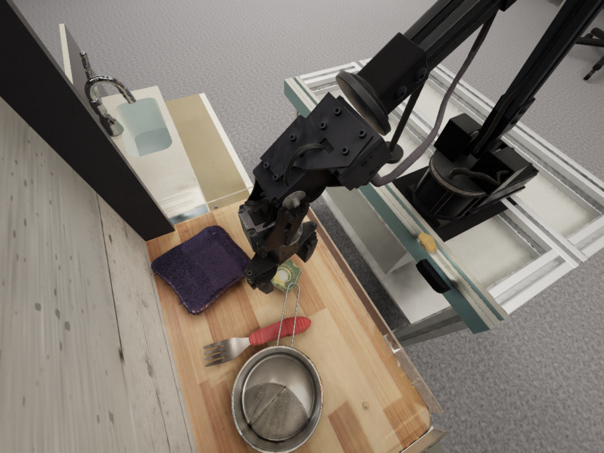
Q: Straight-line distance, the dark purple cloth at pixel (x=189, y=275) to the metal pan at pixel (x=263, y=404)?
A: 7.2 inches
Q: what's the gap in depth from the dark purple cloth at pixel (x=189, y=275) to pixel (x=218, y=71)
A: 45.7 inches
Q: What is the direct line distance between pixel (x=377, y=266) and the flat beige panel at pixel (x=242, y=170)?
A: 17.8 inches
Q: Find which of the flat beige panel at pixel (x=242, y=170) and the metal pan at pixel (x=263, y=404) lies farther from the camera.
A: the flat beige panel
Q: What is the Euclidean distance between pixel (x=218, y=71) and pixel (x=310, y=148)?
A: 66.1 inches
Q: Check: pixel (x=377, y=266) nearer than 13 inches to camera?
A: no
